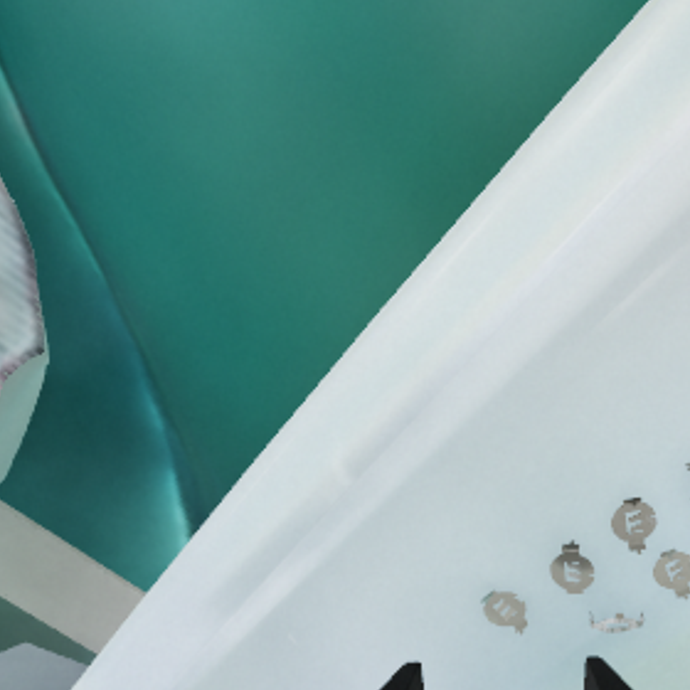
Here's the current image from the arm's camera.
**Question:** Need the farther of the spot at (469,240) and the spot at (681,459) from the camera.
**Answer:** the spot at (681,459)

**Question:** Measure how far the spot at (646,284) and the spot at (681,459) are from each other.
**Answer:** around 6 cm

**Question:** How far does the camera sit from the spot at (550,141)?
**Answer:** around 9 cm

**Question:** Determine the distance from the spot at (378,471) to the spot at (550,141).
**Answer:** around 7 cm

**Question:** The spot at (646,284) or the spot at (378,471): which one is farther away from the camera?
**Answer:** the spot at (646,284)

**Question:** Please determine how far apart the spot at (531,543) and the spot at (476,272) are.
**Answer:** around 14 cm

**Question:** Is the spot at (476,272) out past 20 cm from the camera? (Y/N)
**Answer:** N

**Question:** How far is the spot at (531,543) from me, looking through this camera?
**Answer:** around 20 cm

